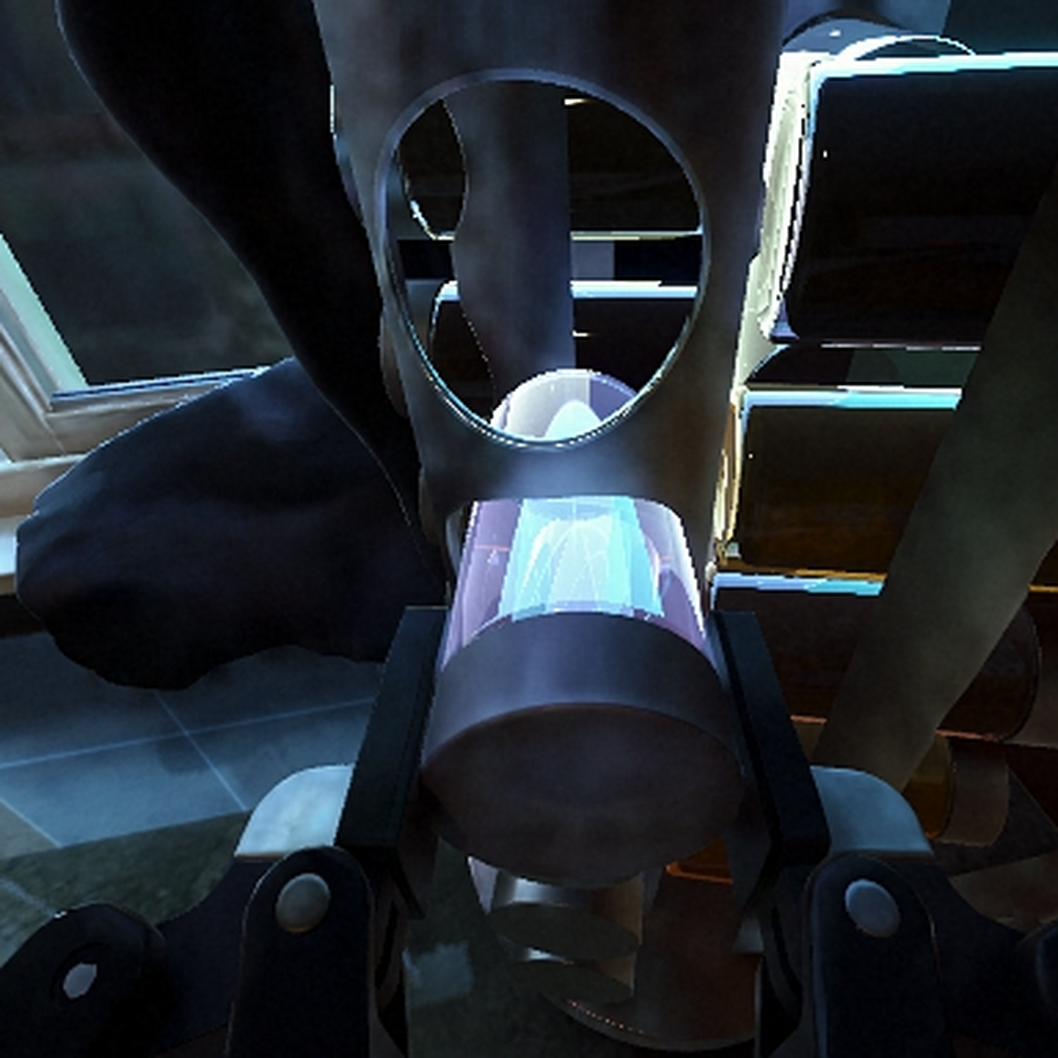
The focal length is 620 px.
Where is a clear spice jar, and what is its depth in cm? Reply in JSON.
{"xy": [516, 582], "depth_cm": 8.7}
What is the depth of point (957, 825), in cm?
18.5
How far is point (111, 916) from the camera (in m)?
0.060
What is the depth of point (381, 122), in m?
0.074
